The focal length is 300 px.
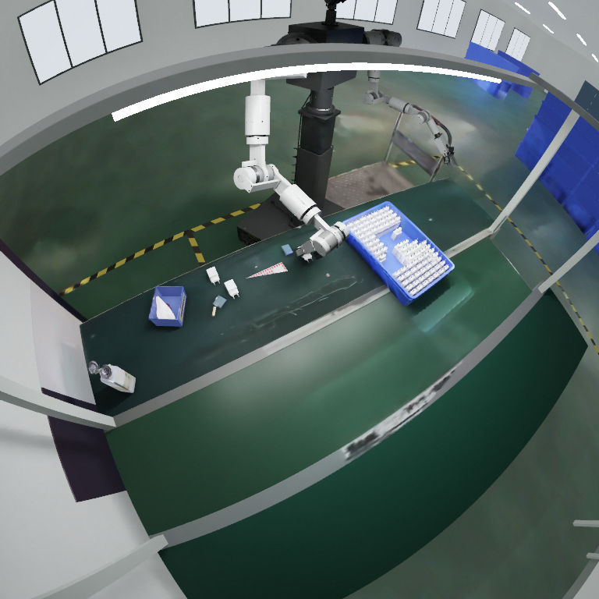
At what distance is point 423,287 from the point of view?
1122 mm

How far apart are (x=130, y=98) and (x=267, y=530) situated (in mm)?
1116

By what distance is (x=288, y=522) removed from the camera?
0.746 m

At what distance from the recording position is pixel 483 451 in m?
0.864

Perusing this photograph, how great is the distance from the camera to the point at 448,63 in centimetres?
53.0

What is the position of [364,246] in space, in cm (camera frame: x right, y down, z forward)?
(26.6, -21.5, 117.5)

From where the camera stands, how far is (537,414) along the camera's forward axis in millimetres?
928

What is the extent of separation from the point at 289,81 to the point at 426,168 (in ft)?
5.433

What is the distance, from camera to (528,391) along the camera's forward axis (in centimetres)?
98.0

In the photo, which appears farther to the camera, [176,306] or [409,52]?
[176,306]

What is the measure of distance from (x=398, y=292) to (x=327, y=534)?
0.923m

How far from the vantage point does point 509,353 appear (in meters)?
1.066

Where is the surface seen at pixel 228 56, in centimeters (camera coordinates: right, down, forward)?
(-11.8, -40.7, 36.8)

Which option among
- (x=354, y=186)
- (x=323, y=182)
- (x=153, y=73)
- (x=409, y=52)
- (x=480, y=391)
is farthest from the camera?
(x=354, y=186)

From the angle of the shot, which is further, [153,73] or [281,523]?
[281,523]

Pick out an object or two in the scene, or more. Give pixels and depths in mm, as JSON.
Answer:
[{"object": "small blue bin", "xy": [173, 296], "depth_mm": 1104}, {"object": "white bottle", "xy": [126, 382], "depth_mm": 862}, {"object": "blue tray", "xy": [356, 246], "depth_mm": 1228}]

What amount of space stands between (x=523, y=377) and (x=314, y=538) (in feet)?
3.501

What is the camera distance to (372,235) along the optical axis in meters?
1.239
